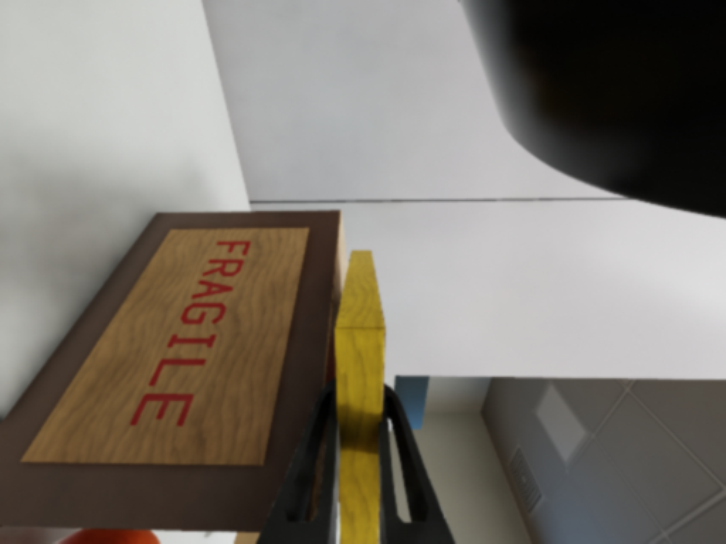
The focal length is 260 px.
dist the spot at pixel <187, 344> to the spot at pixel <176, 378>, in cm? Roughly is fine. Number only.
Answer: 2
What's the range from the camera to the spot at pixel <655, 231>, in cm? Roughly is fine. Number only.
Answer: 42
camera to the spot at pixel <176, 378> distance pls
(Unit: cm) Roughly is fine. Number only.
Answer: 14
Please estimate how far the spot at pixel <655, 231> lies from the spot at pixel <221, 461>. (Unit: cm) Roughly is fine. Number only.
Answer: 64
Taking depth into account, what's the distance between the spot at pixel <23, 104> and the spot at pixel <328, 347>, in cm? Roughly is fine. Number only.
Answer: 22
